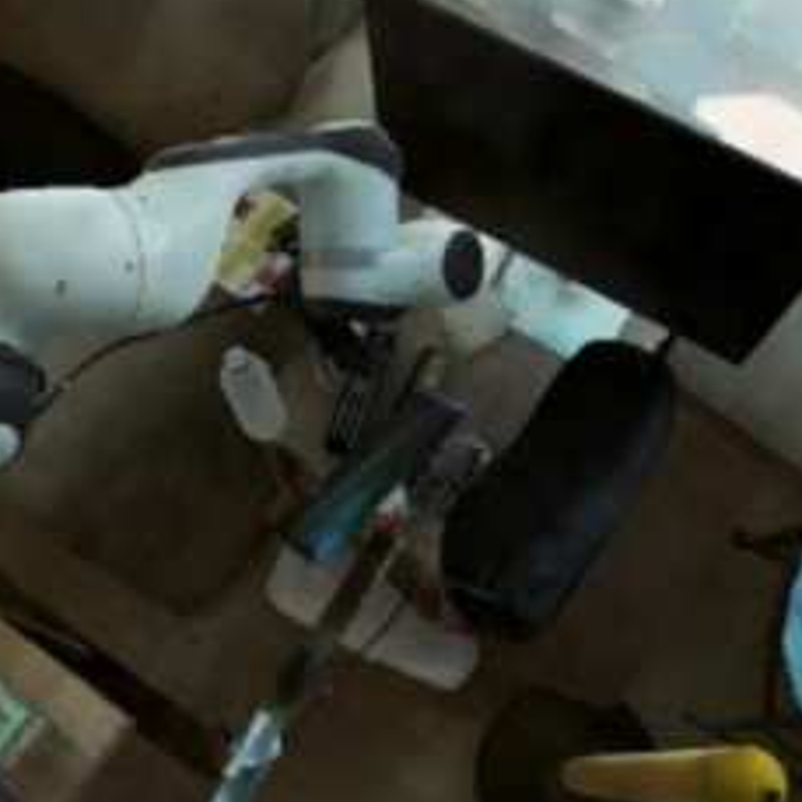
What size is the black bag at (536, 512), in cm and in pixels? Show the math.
Real size ≈ 41.1 cm
Edges: (465, 619), (645, 350)
Size in pixels = √((645 − 465)² + (619 − 350)²) = 324 px
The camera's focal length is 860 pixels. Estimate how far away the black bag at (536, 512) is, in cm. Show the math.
Distance from the camera = focal length × real size / size in pixels = 860 × 41.1 / 324 = 109.1 cm
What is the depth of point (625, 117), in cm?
86.3
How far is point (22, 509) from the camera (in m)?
1.083
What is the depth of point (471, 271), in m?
0.853
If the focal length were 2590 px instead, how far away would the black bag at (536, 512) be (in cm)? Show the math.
Distance from the camera = focal length × real size / size in pixels = 2590 × 41.1 / 324 = 328.5 cm
